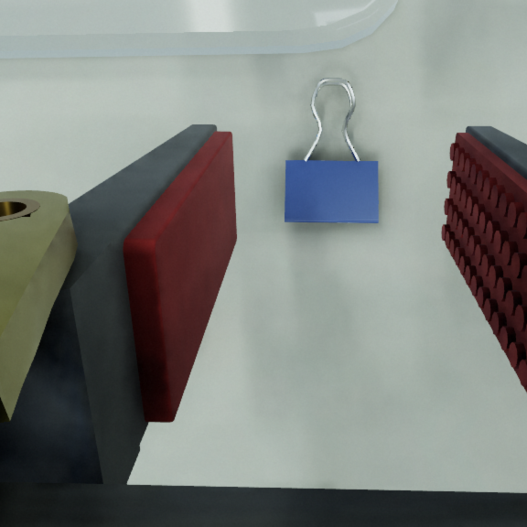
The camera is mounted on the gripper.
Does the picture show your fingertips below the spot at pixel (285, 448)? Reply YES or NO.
NO
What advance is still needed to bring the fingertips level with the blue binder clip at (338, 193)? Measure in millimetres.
64mm
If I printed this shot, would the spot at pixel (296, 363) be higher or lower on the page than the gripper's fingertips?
lower
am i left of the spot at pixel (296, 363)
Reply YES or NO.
NO
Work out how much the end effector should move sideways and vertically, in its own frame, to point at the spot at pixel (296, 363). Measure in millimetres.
10mm to the left, then 80mm down
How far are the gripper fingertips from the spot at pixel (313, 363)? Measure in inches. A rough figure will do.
4in
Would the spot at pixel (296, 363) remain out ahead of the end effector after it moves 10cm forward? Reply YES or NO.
NO
